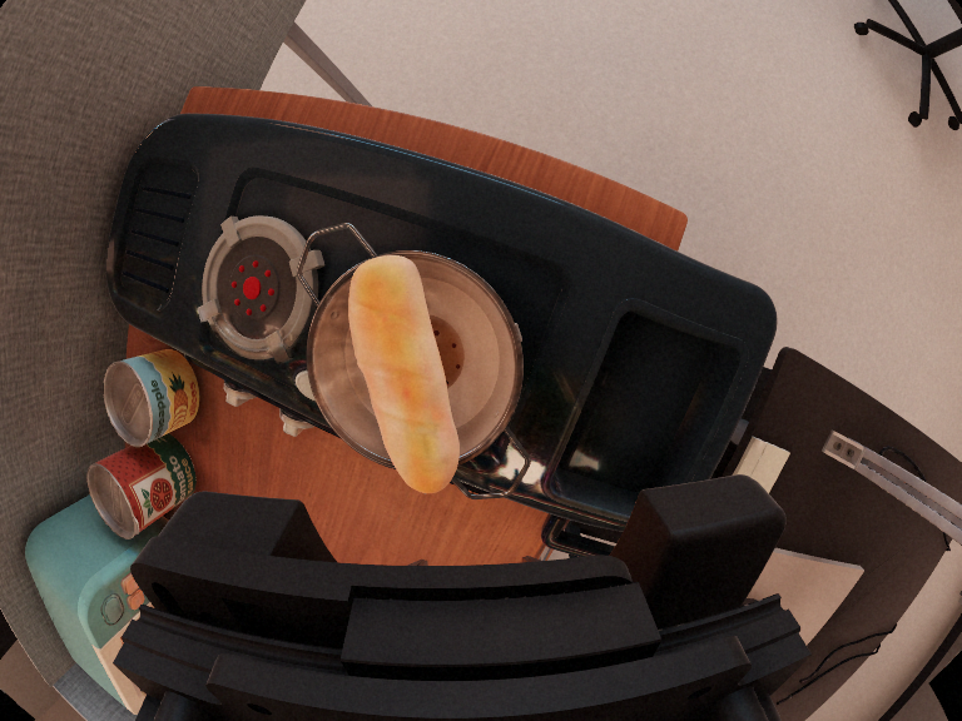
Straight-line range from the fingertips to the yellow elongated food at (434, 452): 0.049 metres.
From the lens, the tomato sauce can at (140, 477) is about 0.229 metres away.
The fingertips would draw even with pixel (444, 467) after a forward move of 0.027 metres.
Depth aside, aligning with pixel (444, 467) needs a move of 0.011 metres left and 0.030 metres up.
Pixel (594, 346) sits 0.116 metres from the gripper's fingertips.
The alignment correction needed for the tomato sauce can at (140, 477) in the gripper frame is 0.254 metres left and 0.038 metres down.
